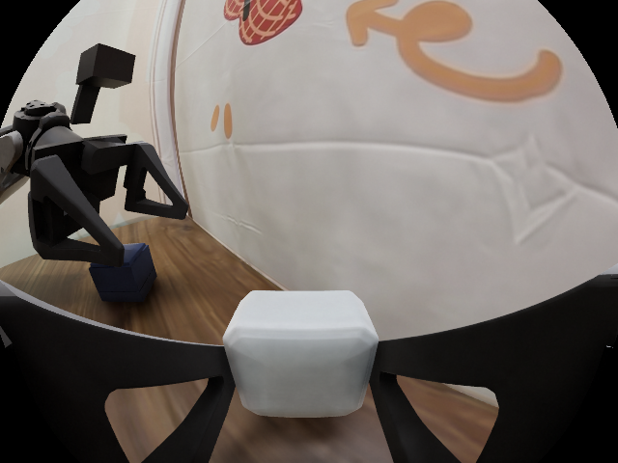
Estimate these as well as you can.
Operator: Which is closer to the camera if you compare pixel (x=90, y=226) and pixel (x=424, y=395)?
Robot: pixel (x=90, y=226)
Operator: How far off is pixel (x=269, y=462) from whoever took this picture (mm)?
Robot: 79
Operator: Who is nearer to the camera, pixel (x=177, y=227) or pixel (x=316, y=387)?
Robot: pixel (x=316, y=387)
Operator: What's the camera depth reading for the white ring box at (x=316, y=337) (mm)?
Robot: 59
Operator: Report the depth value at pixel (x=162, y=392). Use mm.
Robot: 111
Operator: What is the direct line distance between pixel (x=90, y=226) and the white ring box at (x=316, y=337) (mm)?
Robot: 122
